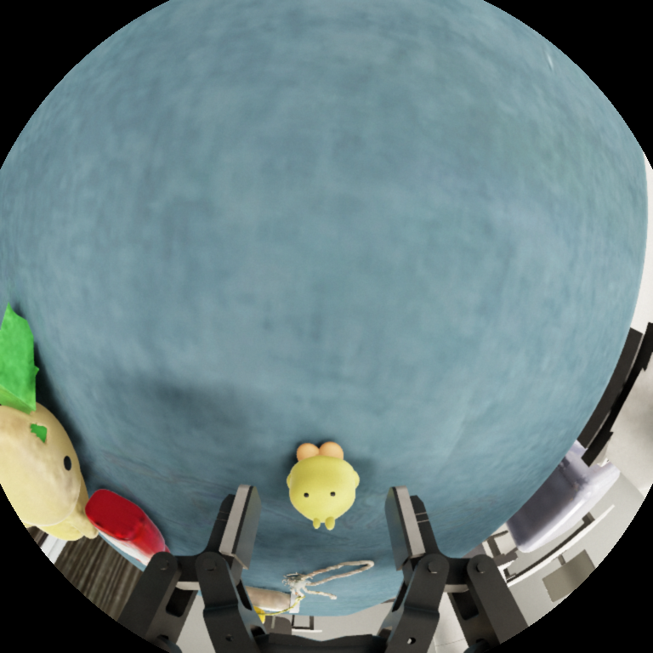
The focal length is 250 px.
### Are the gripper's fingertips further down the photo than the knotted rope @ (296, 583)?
No.

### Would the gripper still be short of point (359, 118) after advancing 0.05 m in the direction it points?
no

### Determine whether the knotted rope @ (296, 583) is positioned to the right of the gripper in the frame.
no

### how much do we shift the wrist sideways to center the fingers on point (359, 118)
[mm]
The left/right displacement of point (359, 118) relative to the tool tip is 14 mm to the right.

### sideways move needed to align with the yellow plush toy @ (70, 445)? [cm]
The left-right offset of the yellow plush toy @ (70, 445) with respect to the end effector is 20.6 cm to the left.

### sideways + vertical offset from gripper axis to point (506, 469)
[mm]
Aligning the claw with point (506, 469) in the tool frame takes 137 mm to the right and 36 mm down.

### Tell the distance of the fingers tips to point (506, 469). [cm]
Point (506, 469) lies roughly 14.4 cm from the fingertips.

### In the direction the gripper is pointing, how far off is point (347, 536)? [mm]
Moving straight along its axis, the tool tip reaches the level of point (347, 536) after 24 mm.

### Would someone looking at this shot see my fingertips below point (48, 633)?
No.

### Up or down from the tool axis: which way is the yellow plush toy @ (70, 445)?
In the gripper frame, the vertical direction toward the yellow plush toy @ (70, 445) is down.

